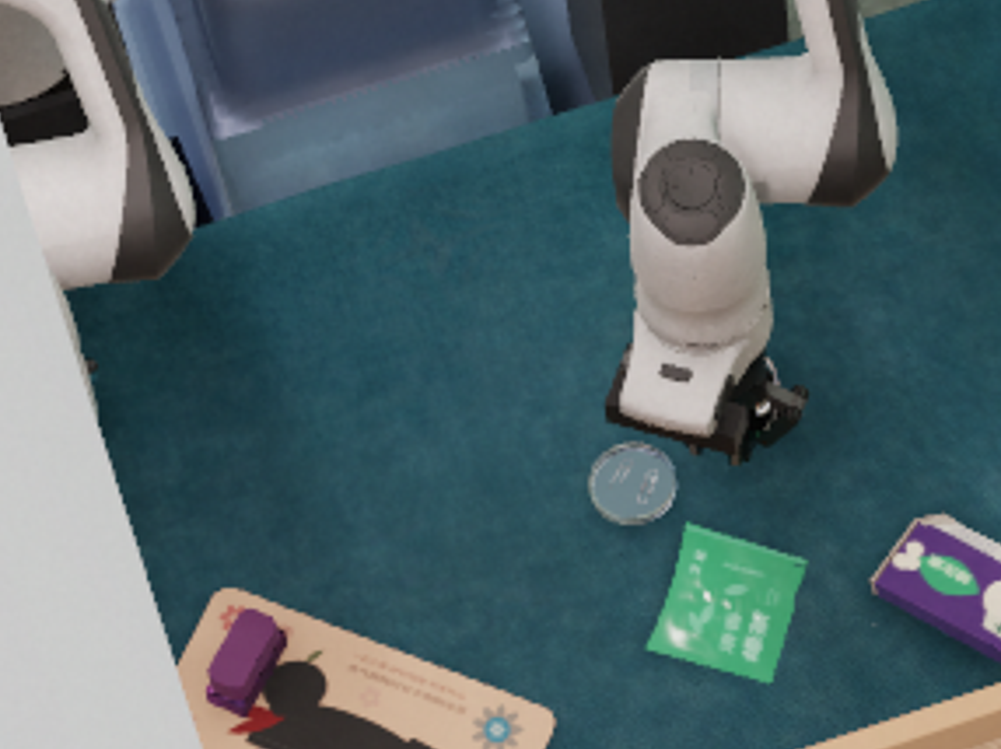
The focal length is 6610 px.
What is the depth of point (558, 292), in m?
4.653
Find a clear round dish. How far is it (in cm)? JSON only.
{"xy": [624, 512], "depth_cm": 456.4}
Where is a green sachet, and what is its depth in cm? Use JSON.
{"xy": [747, 593], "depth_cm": 452.8}
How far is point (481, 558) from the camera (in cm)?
455.1
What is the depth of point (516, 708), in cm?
449.0
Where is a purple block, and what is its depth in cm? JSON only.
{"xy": [250, 649], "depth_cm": 447.3}
